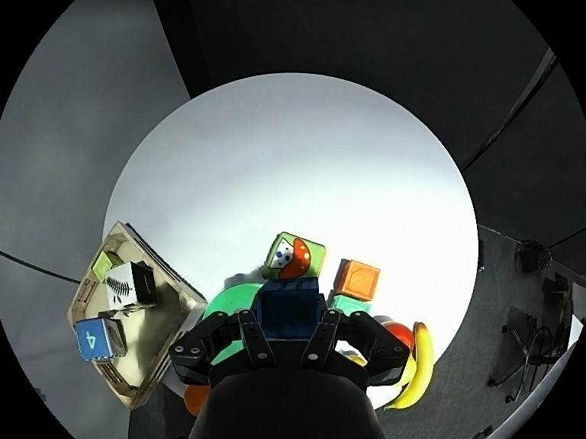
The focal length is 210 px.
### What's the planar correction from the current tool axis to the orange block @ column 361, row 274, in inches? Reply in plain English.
The alignment correction needed for the orange block @ column 361, row 274 in the tool frame is 4.4 inches right and 0.8 inches down.

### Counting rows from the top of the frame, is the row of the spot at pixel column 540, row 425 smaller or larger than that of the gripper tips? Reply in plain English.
The row number is larger for the spot at pixel column 540, row 425.

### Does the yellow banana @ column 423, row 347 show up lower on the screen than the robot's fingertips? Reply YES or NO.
YES.

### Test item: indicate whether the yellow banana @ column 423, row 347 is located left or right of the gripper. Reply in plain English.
To line up with the yellow banana @ column 423, row 347, the gripper must shift right.

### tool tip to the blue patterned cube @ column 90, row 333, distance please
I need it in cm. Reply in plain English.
The gap between the jaw tips and the blue patterned cube @ column 90, row 333 is about 40.3 centimetres.

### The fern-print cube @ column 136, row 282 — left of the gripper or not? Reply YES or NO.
YES

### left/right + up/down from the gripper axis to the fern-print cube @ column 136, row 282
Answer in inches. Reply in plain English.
In the tool frame, pointing the fingers straight at the fern-print cube @ column 136, row 282 calls for a shift of 10.6 inches left and 1.5 inches down.

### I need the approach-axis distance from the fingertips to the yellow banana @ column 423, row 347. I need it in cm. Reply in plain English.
The forward distance from the fingertips along the gripper's pointing direction to the yellow banana @ column 423, row 347 is 7.3 centimetres.

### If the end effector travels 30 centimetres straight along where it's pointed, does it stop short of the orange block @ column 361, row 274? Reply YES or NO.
NO

